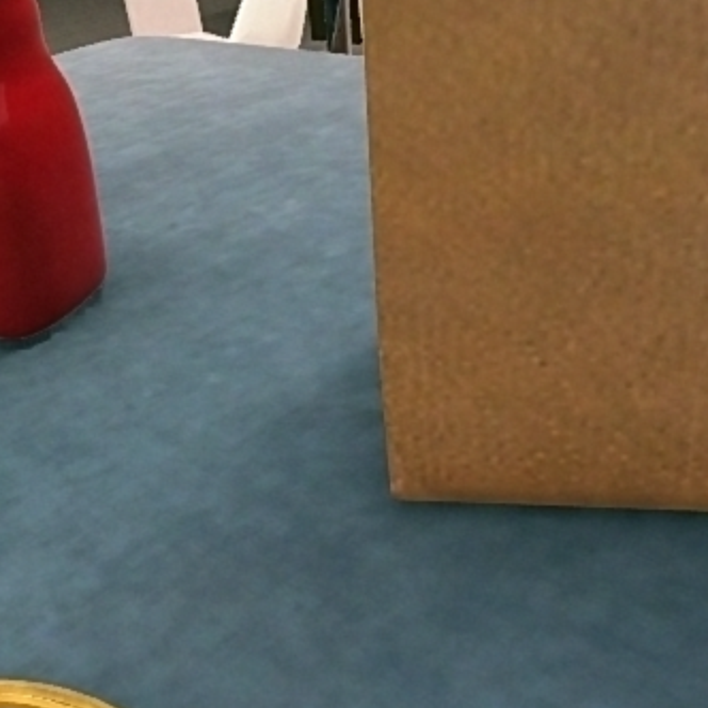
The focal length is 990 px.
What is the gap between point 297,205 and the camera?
0.505m

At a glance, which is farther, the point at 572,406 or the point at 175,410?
the point at 175,410

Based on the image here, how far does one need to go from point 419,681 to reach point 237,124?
47.7 cm

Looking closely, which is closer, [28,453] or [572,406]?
[572,406]

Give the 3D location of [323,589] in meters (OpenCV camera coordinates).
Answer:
(-0.009, 0.061, 0.262)

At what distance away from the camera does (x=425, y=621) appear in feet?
0.821

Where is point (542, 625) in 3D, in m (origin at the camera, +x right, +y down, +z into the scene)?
(0.044, 0.065, 0.248)

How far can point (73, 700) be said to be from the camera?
0.207 meters

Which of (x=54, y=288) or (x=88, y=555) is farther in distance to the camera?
(x=54, y=288)

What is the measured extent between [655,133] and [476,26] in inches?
1.85

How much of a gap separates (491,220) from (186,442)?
0.134 metres

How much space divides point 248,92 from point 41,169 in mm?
369

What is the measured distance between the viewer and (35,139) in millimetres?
365

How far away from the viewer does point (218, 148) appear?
603 mm

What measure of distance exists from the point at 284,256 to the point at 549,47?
0.241 metres

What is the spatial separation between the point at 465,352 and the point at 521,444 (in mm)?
32

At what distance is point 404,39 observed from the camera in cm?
22.4

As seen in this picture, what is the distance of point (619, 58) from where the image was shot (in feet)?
0.725

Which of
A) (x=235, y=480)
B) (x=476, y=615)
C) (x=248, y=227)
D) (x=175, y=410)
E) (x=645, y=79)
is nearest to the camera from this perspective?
(x=645, y=79)

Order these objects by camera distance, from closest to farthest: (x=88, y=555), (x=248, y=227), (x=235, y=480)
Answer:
1. (x=88, y=555)
2. (x=235, y=480)
3. (x=248, y=227)

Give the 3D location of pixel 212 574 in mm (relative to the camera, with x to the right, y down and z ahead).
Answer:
(-39, 59, 268)

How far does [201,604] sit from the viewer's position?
10.19 inches

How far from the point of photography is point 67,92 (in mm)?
384
